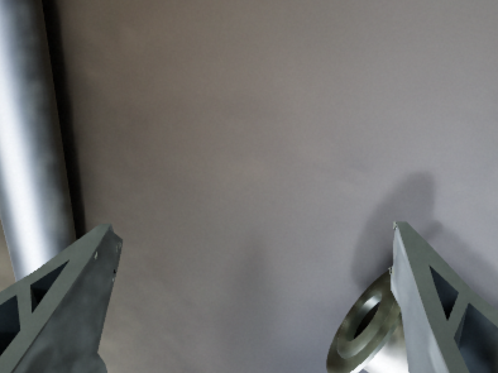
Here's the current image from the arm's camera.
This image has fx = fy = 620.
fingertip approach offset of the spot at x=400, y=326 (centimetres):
4.4
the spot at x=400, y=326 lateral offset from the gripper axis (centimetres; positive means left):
-3.1
